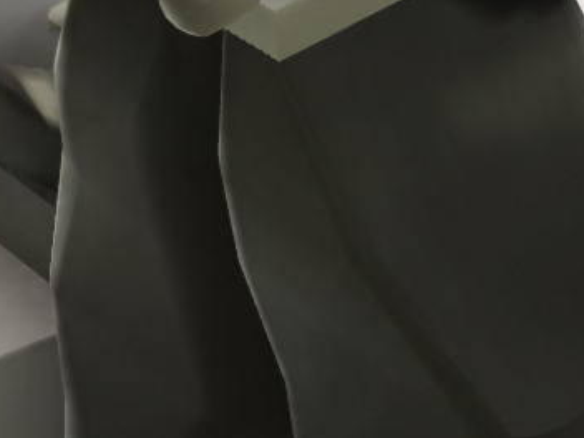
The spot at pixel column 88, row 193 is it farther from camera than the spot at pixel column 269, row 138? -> Yes.
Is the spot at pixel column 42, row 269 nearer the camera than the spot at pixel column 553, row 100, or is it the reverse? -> The spot at pixel column 553, row 100.
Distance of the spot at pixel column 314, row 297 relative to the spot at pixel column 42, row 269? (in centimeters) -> Roughly 9 centimetres.
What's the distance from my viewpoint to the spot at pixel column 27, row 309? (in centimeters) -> Roughly 36 centimetres.
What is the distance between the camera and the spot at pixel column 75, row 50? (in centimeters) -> Roughly 29 centimetres.
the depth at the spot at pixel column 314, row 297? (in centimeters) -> Roughly 27 centimetres.
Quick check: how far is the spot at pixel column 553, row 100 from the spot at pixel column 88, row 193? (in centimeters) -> Roughly 7 centimetres.
